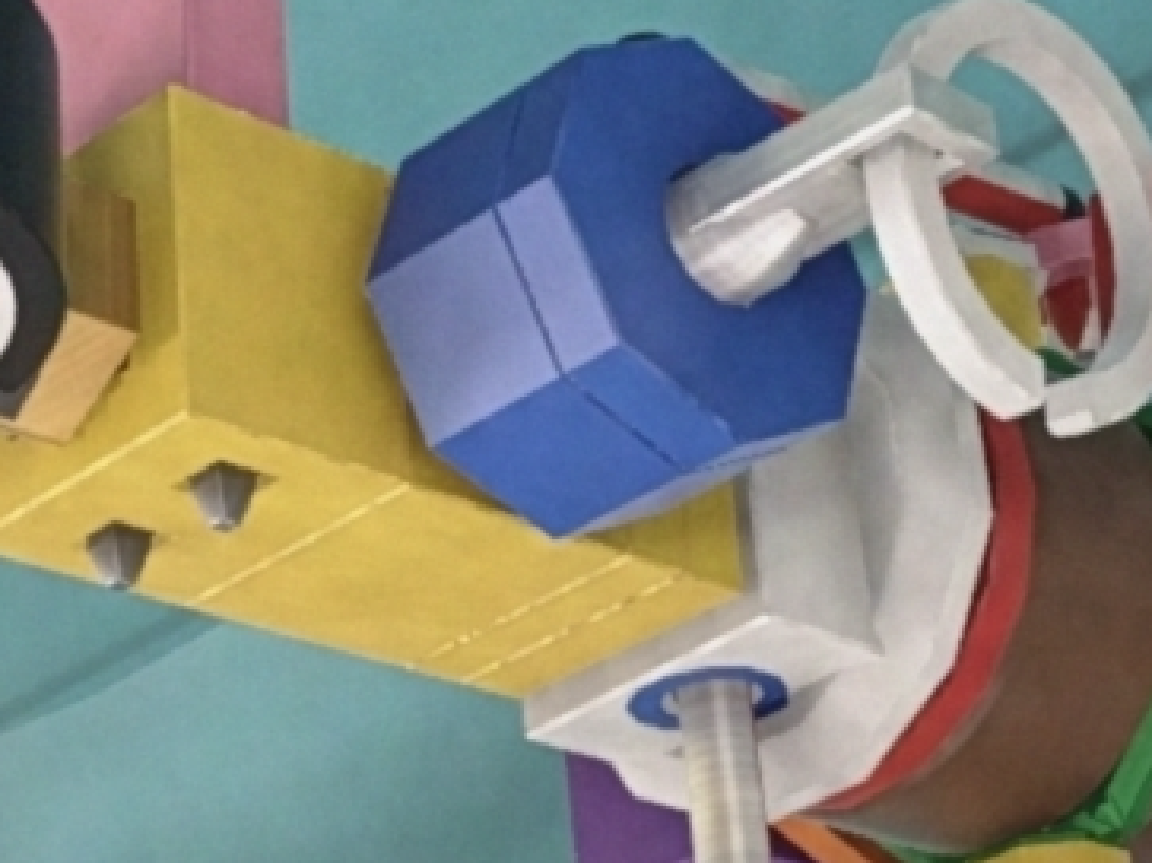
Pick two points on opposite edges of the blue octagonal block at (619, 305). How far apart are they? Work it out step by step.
Real size ≈ 3.2 cm
Opposite edges: (511, 89), (710, 488)
Size in the image = √((710 - 511)² + (488 - 89)²) = 446 px
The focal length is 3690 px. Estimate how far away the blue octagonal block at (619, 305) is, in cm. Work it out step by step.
Distance from the camera = focal length × real size / size in the image = 3690 × 3.2 / 446 = 26.5 cm
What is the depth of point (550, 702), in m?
0.30
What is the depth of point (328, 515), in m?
0.27
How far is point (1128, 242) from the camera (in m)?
0.27
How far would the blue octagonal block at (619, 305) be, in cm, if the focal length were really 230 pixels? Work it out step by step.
Distance from the camera = focal length × real size / size in the image = 230 × 3.2 / 446 = 1.7 cm
